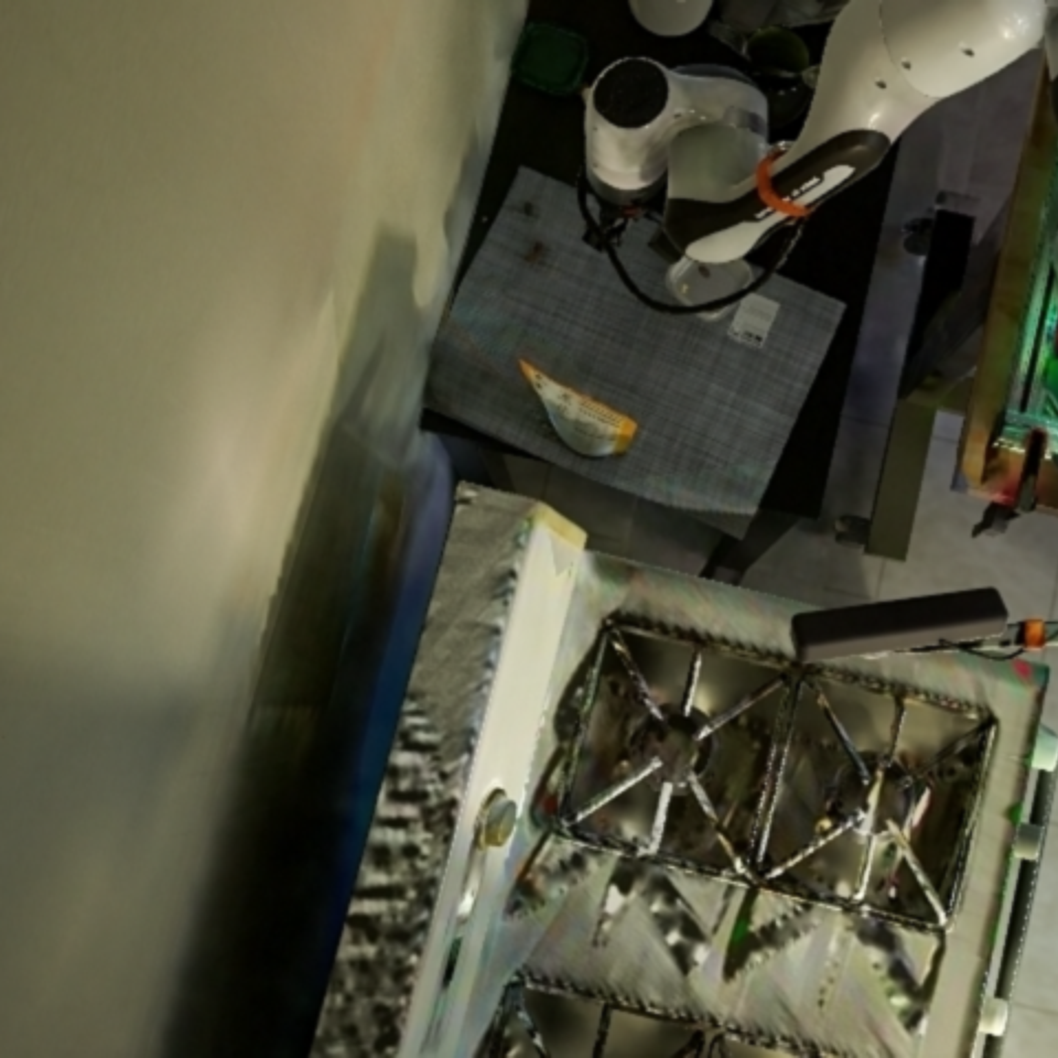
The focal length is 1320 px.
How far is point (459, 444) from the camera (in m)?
1.697
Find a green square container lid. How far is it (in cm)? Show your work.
Location: (552, 45)
Endpoints: (516, 44), (586, 72)
Apparent size = sqrt((586 - 516)^2 + (72 - 44)^2) = 75 px
Real size ≈ 9.7 cm
Depth = focal length * real size / apparent size = 1320 * 9.7 / 75 = 170.7 cm
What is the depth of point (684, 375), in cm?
162.6
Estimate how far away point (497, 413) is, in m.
1.608
